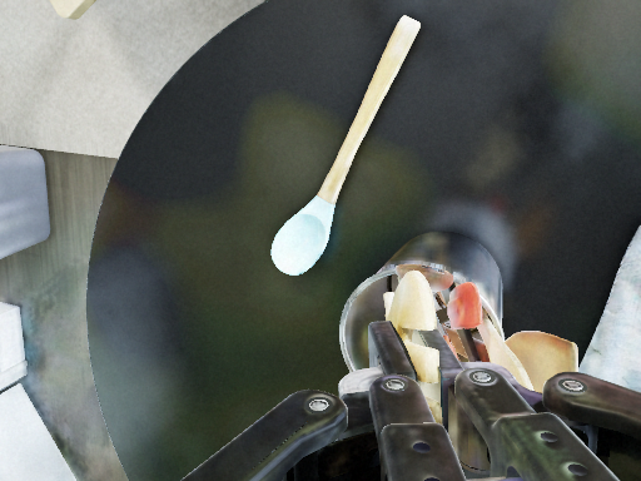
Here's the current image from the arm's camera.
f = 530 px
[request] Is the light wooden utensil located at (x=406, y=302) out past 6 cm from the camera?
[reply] Yes.
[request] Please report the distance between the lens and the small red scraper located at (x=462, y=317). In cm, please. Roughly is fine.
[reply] Close to 42 cm.
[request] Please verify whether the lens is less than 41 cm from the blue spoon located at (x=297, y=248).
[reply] No.
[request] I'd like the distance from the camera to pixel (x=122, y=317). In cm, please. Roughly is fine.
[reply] Roughly 79 cm from the viewpoint.
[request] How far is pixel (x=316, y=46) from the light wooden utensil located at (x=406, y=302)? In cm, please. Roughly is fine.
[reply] I get 49 cm.
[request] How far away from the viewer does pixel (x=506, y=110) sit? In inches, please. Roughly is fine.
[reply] Around 21 in.
